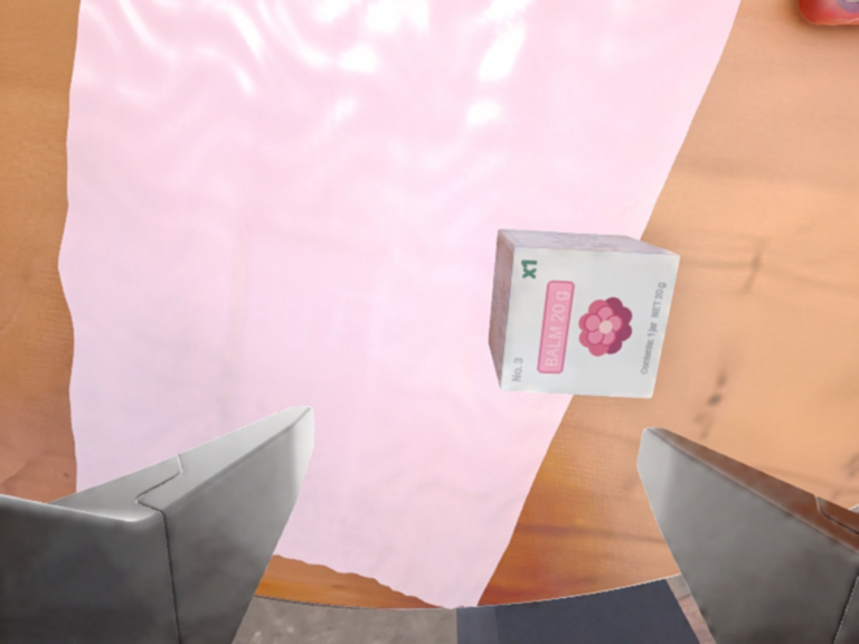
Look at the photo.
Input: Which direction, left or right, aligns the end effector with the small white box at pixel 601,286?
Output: right
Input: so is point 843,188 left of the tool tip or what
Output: nope
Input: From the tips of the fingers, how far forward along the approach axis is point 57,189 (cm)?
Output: around 7.6 centimeters
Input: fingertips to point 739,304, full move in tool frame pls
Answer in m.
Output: right 0.102 meters / up 0.013 meters / forward 0.078 meters
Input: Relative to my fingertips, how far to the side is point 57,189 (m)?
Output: left 0.147 meters
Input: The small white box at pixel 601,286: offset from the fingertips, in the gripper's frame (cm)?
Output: right 3.6 centimeters / up 2.9 centimeters / forward 3.3 centimeters
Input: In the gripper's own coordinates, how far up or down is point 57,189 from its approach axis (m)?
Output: up 0.054 meters
